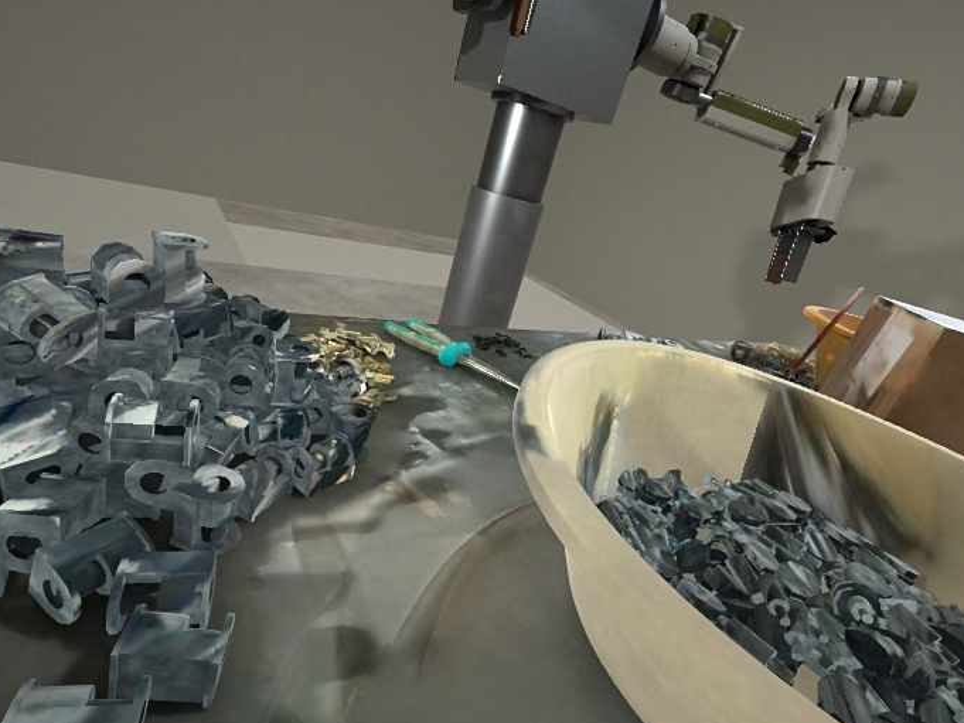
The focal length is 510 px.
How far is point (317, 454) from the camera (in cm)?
33.5
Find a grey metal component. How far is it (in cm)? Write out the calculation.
Pixel: (150, 435)
Edge pixels: (150, 459), (153, 400)
Apparent size = sqrt((153 - 150)^2 + (459 - 400)^2) = 59 px
True size: about 2.9 cm
Depth = focal length * true size / apparent size = 510 * 2.9 / 59 = 25.1 cm
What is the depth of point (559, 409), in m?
0.336
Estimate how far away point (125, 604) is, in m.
0.214
